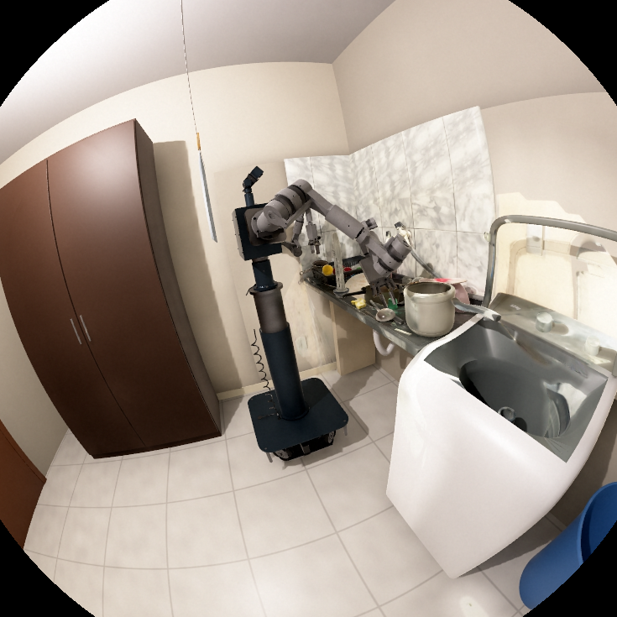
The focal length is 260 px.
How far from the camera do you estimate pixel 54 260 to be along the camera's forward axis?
2.992 feet

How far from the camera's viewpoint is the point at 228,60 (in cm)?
115.0

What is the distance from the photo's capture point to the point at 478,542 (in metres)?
0.405

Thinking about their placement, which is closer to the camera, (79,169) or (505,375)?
(505,375)

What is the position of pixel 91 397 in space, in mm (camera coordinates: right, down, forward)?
(-1427, 577, 1185)

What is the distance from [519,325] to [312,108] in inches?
74.90

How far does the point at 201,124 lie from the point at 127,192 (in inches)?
31.20

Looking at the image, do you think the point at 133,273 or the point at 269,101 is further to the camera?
the point at 269,101

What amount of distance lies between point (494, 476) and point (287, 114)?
7.189 feet

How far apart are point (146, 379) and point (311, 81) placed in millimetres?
2399

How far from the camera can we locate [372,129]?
1362mm

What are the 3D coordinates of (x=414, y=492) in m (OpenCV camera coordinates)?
(0.414, 0.716, 0.758)

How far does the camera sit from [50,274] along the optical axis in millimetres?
920

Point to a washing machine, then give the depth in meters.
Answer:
(522,441), 0.372 meters

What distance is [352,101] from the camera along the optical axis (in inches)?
55.66

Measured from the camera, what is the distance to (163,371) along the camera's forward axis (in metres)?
1.326

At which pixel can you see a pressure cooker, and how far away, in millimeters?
[433,310], 816 millimeters

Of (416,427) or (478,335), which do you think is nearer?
(416,427)

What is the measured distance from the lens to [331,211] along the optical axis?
2.415 feet

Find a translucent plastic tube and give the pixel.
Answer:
(336,254)
